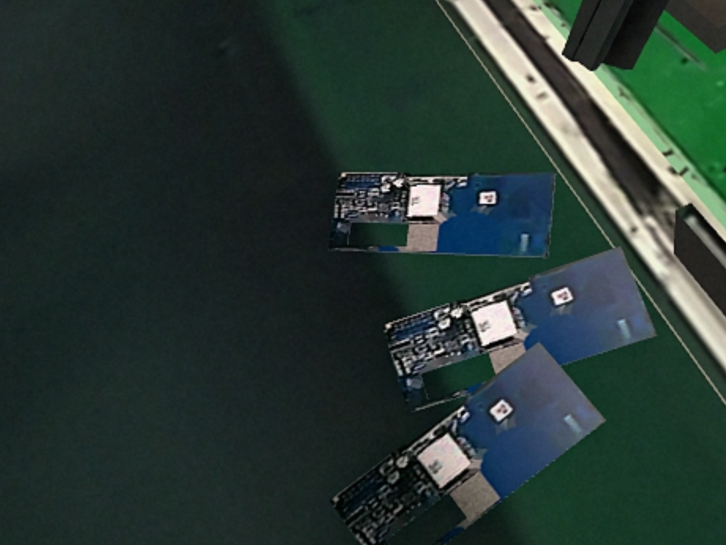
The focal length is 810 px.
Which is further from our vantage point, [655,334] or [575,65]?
[575,65]

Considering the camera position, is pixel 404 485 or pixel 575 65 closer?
pixel 404 485

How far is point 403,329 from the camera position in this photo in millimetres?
325

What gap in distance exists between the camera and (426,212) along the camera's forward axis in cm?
35.3

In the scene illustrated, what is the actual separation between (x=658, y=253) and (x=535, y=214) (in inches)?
2.02

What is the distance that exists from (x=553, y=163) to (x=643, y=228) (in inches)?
2.03

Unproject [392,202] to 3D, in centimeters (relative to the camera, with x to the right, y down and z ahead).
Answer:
(1.3, -3.1, 36.1)

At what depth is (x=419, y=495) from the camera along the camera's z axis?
0.291 metres

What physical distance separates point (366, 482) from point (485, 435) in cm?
4.7

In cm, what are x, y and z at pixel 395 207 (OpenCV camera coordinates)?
(1.5, -2.9, 36.0)

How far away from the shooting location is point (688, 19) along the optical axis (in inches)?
14.34

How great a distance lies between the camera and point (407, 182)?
35.9cm

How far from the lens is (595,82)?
36.8cm

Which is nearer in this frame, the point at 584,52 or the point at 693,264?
the point at 584,52

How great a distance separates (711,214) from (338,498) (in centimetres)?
18.1

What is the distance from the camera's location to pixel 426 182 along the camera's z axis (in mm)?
359

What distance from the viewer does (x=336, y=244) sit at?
14.39 inches
